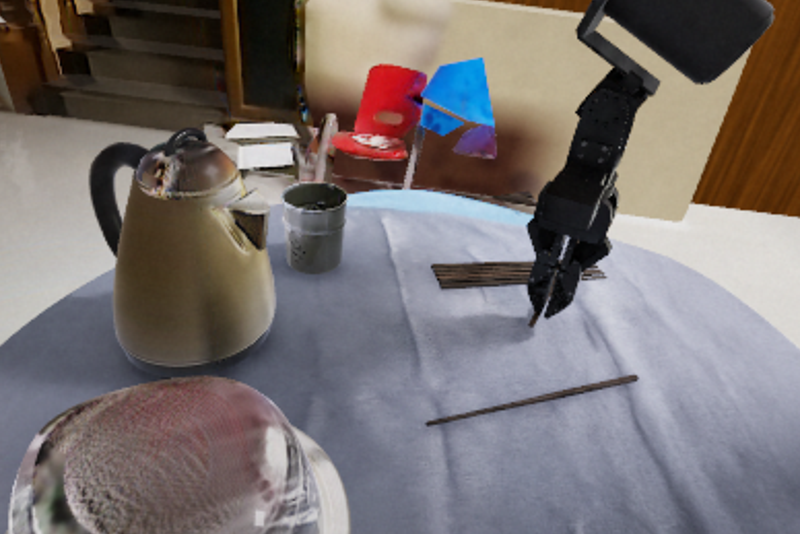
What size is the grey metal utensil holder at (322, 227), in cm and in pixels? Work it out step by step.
Physical size ≈ 12.8 cm
Edges: (314, 181), (314, 274)
Size in pixels = 274 − 181 = 93 px
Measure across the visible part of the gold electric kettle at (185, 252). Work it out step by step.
Physical size ≈ 14.1 cm
Edges: (115, 266), (265, 238)
Size in pixels = √((265 − 115)² + (266 − 238)²) = 153 px
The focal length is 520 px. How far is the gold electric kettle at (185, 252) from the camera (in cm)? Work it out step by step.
Depth = focal length × physical size / size in pixels = 520 × 14.1 / 153 = 47.9 cm
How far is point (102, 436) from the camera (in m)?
0.278
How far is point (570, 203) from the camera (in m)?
0.427
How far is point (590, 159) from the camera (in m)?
0.475
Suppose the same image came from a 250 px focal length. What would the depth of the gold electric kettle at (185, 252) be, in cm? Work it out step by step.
Depth = focal length × physical size / size in pixels = 250 × 14.1 / 153 = 23.0 cm
